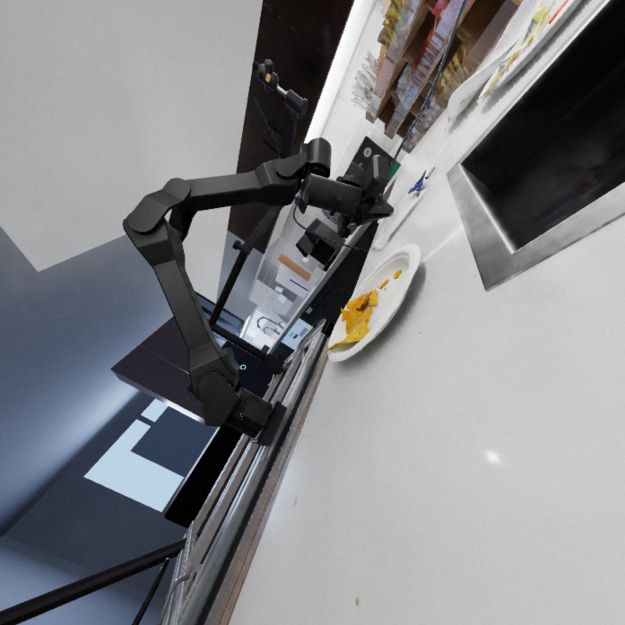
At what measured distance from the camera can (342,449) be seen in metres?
0.14

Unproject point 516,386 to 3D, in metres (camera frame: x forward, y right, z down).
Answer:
(0.071, 0.073, 0.027)

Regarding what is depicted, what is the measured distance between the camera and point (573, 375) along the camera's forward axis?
6.0 centimetres

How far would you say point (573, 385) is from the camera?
0.192 feet

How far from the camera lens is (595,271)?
0.230ft

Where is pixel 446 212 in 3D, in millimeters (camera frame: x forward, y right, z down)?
(221, 144, -107)

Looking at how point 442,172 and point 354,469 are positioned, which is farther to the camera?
point 442,172

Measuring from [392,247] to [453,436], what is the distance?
302 millimetres

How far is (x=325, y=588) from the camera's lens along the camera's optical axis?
9.0 centimetres

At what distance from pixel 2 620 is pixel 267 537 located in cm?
57.9

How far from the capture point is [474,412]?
7.8cm

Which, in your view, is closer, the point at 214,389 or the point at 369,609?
the point at 369,609

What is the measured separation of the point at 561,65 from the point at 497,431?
1.195ft

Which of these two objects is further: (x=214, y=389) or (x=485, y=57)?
(x=485, y=57)

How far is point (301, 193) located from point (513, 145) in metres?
0.32

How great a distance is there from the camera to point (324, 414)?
0.20m

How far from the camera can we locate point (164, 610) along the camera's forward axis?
24.3cm
